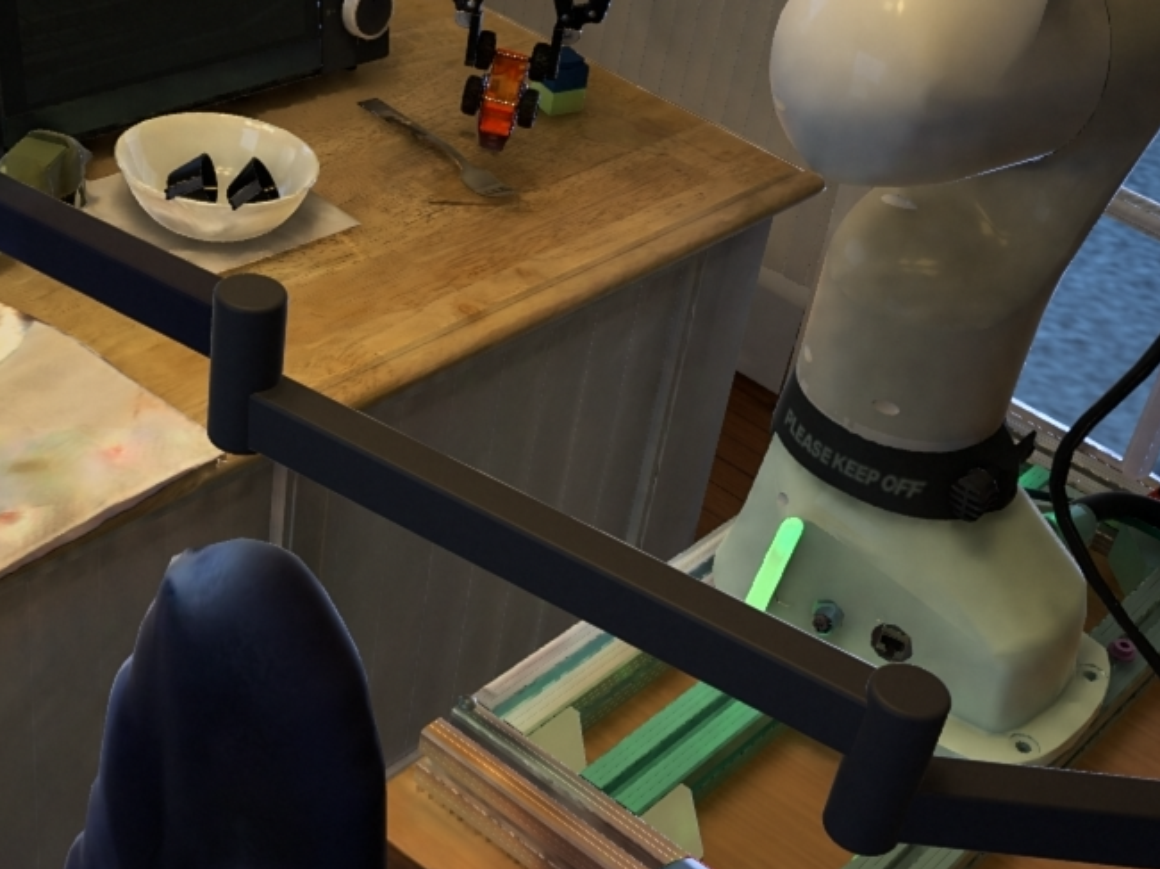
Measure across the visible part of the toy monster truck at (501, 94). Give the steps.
Real size ≈ 7.1 cm
Opposite edges: (489, 149), (511, 51)
Size in pixels = √((511 - 489)² + (149 - 51)²) = 100 px
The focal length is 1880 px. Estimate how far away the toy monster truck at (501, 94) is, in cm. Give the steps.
Distance = focal length · real size / size in pixels = 1880 · 7.1 / 100 = 133.5 cm
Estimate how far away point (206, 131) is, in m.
1.330
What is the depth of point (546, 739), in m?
0.954
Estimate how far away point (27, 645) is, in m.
1.115
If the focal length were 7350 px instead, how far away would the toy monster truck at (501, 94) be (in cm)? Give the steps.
Distance = focal length · real size / size in pixels = 7350 · 7.1 / 100 = 521.9 cm
